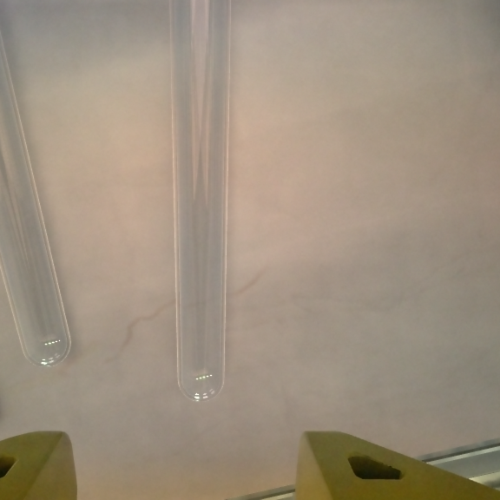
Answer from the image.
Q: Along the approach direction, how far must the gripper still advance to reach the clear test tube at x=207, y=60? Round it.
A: 8 centimeters.
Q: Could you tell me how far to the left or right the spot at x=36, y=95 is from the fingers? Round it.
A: Left: 4 centimeters.
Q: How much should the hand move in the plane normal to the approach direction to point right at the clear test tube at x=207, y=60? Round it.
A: Right: 0 centimeters / up: 3 centimeters.
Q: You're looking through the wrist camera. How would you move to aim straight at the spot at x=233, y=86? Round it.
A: Right: 1 centimeter / up: 2 centimeters.
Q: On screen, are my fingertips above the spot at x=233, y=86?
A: No.
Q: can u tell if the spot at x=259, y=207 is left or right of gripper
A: Right.
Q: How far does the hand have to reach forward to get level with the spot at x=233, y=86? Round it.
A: 9 centimeters.
